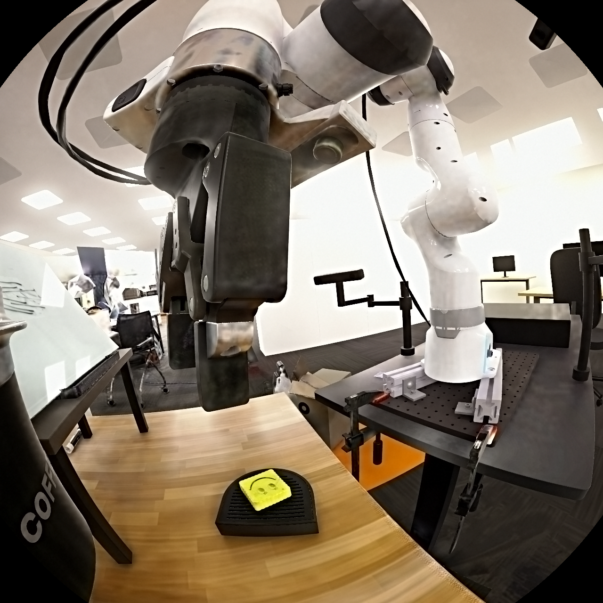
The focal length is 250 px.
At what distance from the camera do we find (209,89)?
0.316 feet

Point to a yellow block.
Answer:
[268,486]

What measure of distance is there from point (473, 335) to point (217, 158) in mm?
491

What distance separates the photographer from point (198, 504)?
26.3 cm

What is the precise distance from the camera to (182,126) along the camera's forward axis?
0.313 ft

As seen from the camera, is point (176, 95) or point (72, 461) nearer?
point (176, 95)

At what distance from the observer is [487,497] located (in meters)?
0.687

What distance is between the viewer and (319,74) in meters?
0.149

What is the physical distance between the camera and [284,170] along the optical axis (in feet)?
0.275

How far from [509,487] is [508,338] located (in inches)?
31.69

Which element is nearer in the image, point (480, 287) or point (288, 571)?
point (288, 571)

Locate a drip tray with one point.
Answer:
(230,502)

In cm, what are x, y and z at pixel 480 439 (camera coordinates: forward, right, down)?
(25.3, 24.7, 19.0)

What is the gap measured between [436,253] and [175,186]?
1.508 feet

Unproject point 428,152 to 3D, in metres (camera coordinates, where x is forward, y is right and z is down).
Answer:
(0.398, 0.251, -0.293)

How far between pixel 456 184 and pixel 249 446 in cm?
60.1

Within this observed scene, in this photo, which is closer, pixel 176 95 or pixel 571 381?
pixel 176 95

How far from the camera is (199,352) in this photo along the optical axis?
0.093 meters

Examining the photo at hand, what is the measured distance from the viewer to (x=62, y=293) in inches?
14.14
